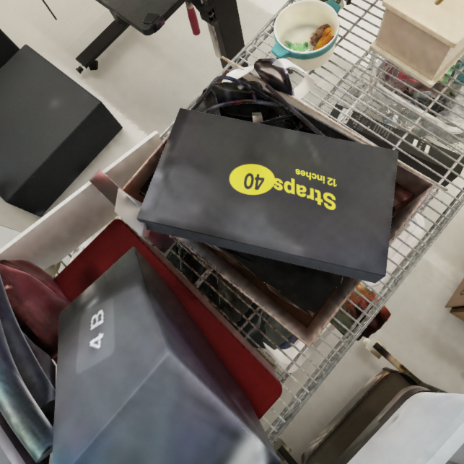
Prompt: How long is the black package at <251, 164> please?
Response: Approximately 10.4 inches

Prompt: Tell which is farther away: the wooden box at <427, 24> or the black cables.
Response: The wooden box

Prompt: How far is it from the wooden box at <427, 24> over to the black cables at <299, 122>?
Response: Approximately 12.6 inches

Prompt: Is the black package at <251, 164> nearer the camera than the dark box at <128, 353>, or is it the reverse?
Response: The dark box

